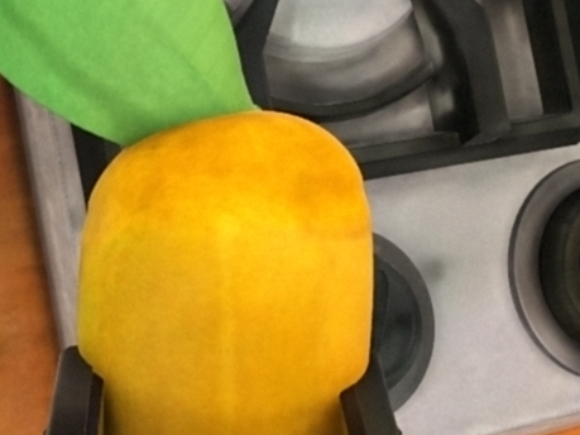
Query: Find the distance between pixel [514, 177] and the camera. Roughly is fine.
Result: 36 cm
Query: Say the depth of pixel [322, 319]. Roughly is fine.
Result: 18 cm
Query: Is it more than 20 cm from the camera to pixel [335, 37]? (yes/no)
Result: yes
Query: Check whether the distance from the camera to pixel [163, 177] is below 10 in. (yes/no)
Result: yes
